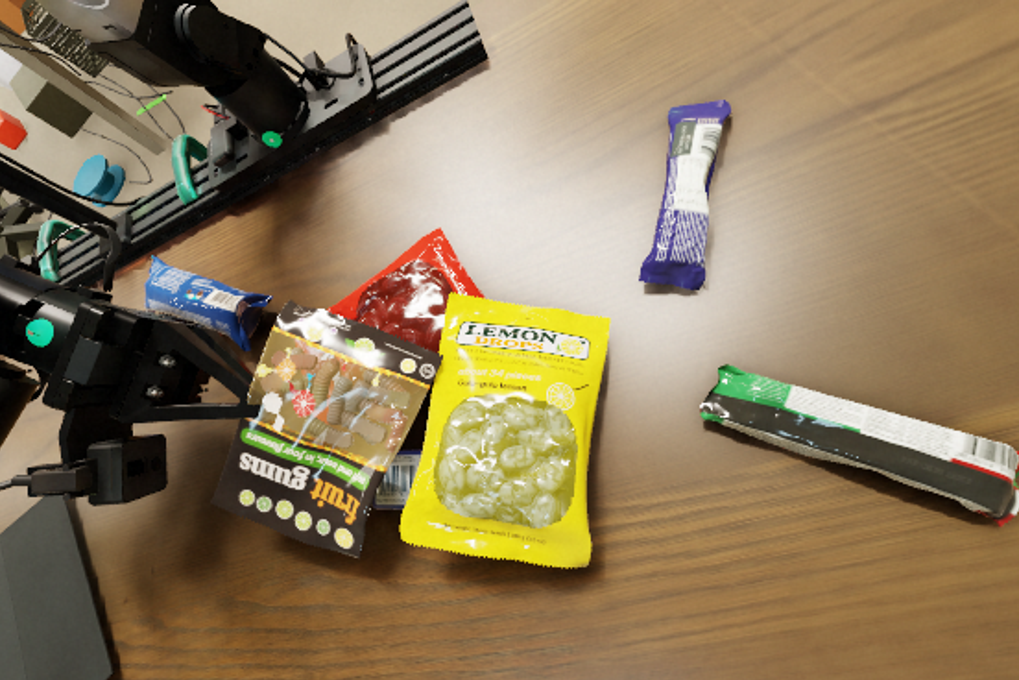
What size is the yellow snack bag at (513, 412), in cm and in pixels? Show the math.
Physical size ≈ 16.0 cm
Edge pixels: (492, 556), (530, 307)
Size in the image = √((530 − 492)² + (556 − 307)²) = 252 px
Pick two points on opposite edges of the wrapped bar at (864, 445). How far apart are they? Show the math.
Physical size ≈ 3.1 cm
Edge pixels: (857, 467), (878, 408)
Size in the image = √((878 − 857)² + (467 − 408)²) = 63 px
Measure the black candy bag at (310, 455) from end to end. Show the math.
Physical size ≈ 15.2 cm
Edge pixels: (278, 532), (365, 325)
Size in the image = √((365 − 278)² + (532 − 325)²) = 225 px
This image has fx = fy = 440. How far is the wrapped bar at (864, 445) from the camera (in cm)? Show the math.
Distance = focal length × physical size / size in the image = 440 × 3.1 / 63 = 21.7 cm
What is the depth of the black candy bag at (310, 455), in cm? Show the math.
Distance = focal length × physical size / size in the image = 440 × 15.2 / 225 = 29.7 cm
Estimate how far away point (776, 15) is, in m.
0.306
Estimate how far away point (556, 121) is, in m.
0.350
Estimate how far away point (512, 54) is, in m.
0.385
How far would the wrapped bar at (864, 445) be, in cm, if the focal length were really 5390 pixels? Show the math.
Distance = focal length × physical size / size in the image = 5390 × 3.1 / 63 = 265.2 cm
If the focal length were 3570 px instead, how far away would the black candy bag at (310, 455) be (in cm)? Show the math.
Distance = focal length × physical size / size in the image = 3570 × 15.2 / 225 = 241.2 cm
